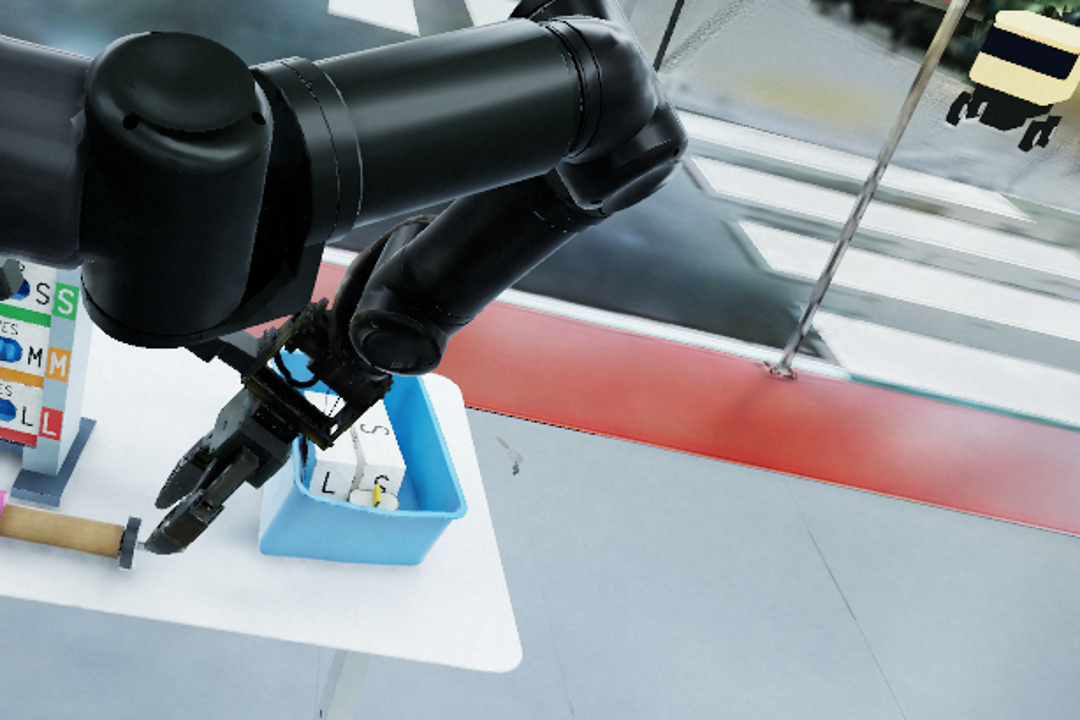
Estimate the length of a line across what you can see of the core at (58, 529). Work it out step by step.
Physical size ≈ 11.0 cm
Edges: (0, 518), (119, 542)
Size in the image = √((119 - 0)² + (542 - 518)²) = 121 px
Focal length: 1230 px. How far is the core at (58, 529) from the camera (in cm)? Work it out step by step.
Distance from the camera = focal length × physical size / size in the image = 1230 × 11.0 / 121 = 111.8 cm
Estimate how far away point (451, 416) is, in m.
1.57
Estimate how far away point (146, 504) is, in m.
1.25
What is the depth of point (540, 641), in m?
2.56
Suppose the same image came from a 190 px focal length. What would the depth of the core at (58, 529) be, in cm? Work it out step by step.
Distance from the camera = focal length × physical size / size in the image = 190 × 11.0 / 121 = 17.3 cm
